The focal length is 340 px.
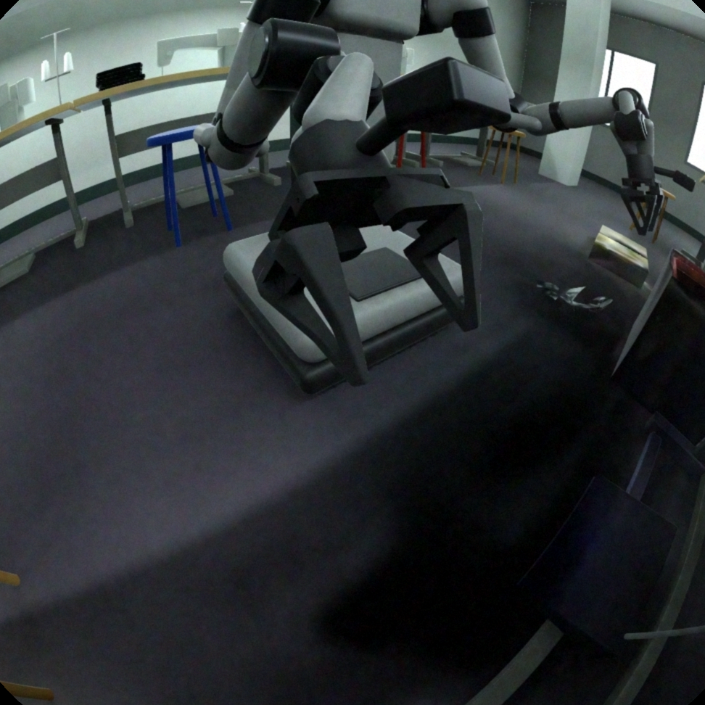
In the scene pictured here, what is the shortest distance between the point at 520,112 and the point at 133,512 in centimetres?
109.6

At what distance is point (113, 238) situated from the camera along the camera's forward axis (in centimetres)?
133.2

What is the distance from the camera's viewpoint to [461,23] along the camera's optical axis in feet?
1.278

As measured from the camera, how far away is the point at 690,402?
1.808 ft

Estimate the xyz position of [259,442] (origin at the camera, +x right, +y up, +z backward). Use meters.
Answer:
(-0.179, -0.172, -0.613)

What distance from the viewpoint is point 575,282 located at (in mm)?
1160

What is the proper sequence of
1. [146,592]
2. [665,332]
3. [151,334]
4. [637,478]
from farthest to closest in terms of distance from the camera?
[151,334] → [665,332] → [637,478] → [146,592]

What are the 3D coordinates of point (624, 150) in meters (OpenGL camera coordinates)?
(0.483, 0.360, -0.378)

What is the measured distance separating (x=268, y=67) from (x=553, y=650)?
803mm

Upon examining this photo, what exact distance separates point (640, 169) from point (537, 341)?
579mm

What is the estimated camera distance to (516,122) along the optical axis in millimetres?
519

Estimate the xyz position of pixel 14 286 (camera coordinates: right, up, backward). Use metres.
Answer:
(-1.706, 0.331, -1.051)

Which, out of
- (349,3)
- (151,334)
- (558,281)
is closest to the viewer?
(349,3)

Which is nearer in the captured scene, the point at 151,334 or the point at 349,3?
the point at 349,3

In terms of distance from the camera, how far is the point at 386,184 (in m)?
0.163

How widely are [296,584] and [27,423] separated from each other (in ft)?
2.577

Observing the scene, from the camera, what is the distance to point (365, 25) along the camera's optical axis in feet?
1.195

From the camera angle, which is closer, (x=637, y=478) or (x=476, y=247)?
(x=476, y=247)

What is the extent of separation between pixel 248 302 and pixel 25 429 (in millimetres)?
704

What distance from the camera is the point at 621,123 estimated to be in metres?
0.335

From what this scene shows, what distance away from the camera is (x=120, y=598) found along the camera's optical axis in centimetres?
35.5

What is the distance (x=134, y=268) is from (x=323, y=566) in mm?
1237
